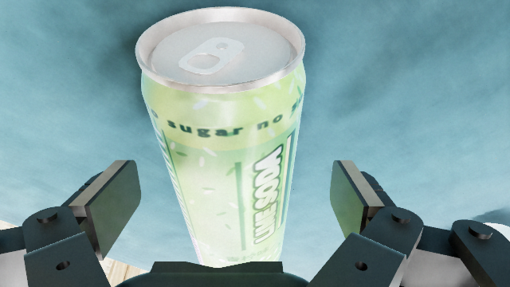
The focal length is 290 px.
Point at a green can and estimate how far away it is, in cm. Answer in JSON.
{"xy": [232, 140], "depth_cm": 8.6}
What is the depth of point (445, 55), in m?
0.129
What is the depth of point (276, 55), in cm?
9.3
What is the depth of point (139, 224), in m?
0.231
